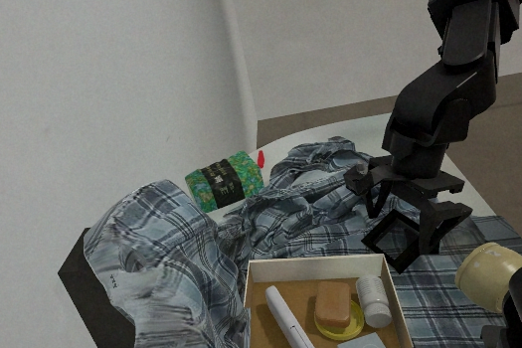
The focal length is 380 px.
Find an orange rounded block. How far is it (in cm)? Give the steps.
Location: (336, 313)
Edges: (332, 282), (332, 327)
Apparent size = 327 - 282 = 45 px
Real size ≈ 5.9 cm
Depth = focal length × real size / apparent size = 380 × 5.9 / 45 = 49.8 cm
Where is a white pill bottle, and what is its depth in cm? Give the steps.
Location: (372, 293)
Edges: (365, 275), (381, 327)
Apparent size = √((381 - 365)² + (327 - 275)²) = 54 px
Real size ≈ 6.4 cm
Depth = focal length × real size / apparent size = 380 × 6.4 / 54 = 45.0 cm
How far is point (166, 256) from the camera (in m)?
0.326
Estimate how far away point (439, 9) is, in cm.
53.1
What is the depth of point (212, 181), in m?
0.738
